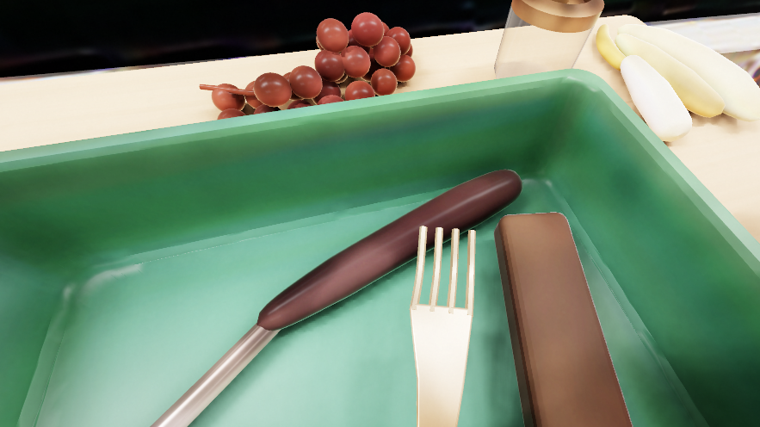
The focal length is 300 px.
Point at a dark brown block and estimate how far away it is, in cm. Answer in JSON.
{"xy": [587, 422], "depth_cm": 11.5}
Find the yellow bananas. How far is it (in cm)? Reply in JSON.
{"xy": [701, 74], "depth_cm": 26.5}
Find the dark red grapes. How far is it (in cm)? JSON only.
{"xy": [386, 44], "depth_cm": 23.1}
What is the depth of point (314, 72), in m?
0.21
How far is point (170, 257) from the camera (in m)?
0.17
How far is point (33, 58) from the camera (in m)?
0.36
